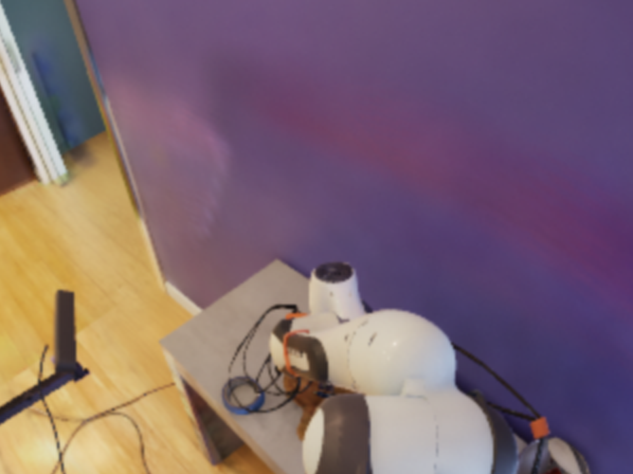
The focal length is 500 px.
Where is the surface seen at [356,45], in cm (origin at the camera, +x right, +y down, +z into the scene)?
(8.9, -35.1, 88.1)

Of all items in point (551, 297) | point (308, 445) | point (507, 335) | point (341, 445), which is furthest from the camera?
point (507, 335)

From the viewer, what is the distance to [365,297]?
4.217 ft

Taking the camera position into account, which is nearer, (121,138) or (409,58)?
(409,58)

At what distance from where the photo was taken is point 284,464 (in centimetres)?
100.7

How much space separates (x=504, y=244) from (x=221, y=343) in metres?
0.755

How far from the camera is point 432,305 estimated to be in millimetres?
1114

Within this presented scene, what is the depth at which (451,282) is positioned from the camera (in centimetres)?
103.5

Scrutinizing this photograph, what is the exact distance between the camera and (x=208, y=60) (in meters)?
1.191

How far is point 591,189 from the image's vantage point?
2.321 ft

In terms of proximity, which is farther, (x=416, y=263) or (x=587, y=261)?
(x=416, y=263)

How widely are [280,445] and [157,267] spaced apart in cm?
145.8

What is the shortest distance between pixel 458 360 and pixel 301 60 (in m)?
0.753

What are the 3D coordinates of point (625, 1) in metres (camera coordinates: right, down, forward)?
(0.422, -0.308, 0.525)

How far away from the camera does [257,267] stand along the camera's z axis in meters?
1.621

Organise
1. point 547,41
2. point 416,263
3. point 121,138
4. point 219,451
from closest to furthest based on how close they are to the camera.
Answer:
point 547,41 → point 416,263 → point 219,451 → point 121,138

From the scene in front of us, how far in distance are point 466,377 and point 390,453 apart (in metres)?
0.823

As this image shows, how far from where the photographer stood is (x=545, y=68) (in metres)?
0.666

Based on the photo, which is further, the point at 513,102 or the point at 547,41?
the point at 513,102

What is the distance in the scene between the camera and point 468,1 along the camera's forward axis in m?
0.687

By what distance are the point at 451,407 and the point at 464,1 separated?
0.577 m

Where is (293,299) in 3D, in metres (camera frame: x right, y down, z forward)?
(-0.064, 0.173, 1.378)

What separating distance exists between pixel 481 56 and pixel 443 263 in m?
0.446
